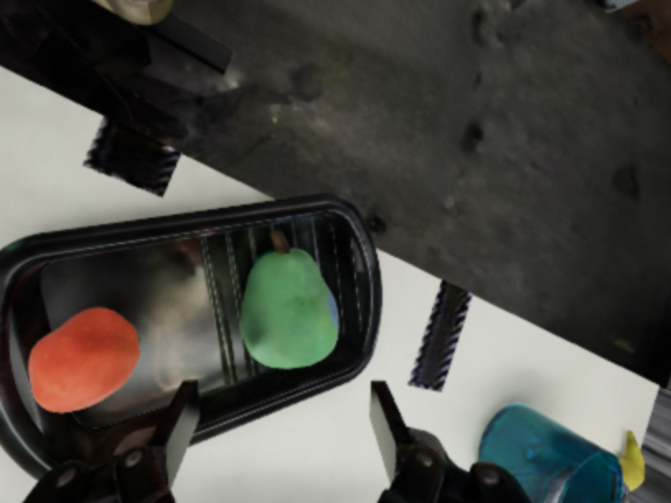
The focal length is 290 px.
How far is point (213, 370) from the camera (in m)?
0.224
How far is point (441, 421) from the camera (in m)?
0.319
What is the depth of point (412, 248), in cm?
126.8
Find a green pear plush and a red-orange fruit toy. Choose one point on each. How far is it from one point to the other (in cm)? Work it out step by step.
Green pear plush: pixel (290, 300), depth: about 19.3 cm
Red-orange fruit toy: pixel (81, 366), depth: about 14.6 cm
Gap across the image: about 10.6 cm
Depth gap = 19.3 - 14.6 = 4.7 cm
Total distance = sqrt(gap across the image^2 + depth gap^2) = sqrt(10.6^2 + 4.7^2) = 11.6 cm
